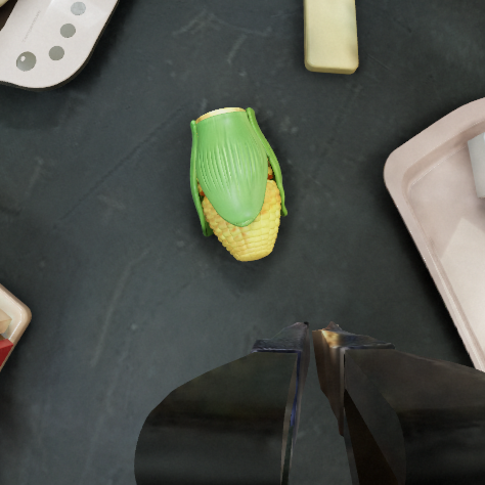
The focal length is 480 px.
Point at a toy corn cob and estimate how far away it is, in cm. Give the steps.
Pixel: (236, 194)
Edge pixels: (195, 169), (267, 169)
Span in pixels = 267 − 195 = 72 px
Real span ≈ 3.5 cm
Depth = focal length × real span ÷ span in pixels = 480 × 3.5 ÷ 72 = 23.3 cm
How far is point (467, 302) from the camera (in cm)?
28.0
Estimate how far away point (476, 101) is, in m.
0.27
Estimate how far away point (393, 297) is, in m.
0.28
